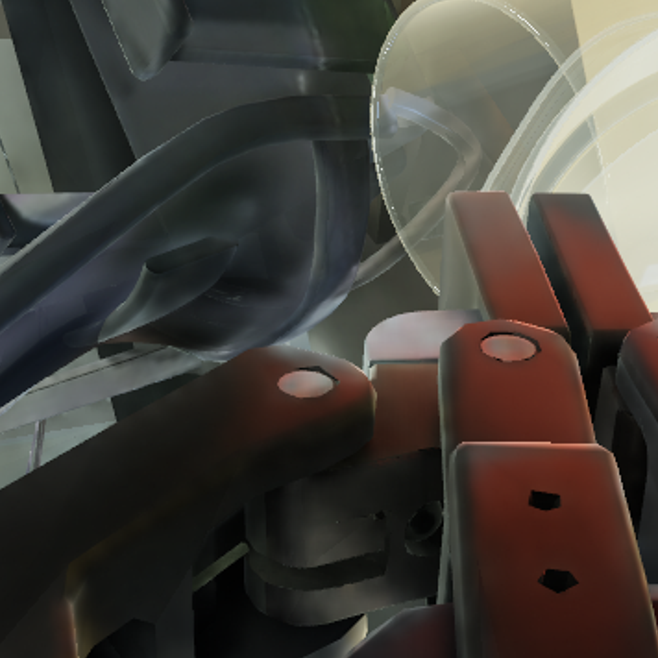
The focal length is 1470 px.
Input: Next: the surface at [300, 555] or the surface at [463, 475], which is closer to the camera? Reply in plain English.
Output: Going with the surface at [463, 475].
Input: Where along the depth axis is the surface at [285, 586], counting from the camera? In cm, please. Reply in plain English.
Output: Around 13 cm.
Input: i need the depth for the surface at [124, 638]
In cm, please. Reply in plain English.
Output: About 11 cm from the camera.
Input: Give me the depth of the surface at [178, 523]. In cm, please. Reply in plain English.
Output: Close to 11 cm.
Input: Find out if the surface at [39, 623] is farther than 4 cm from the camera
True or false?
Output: True
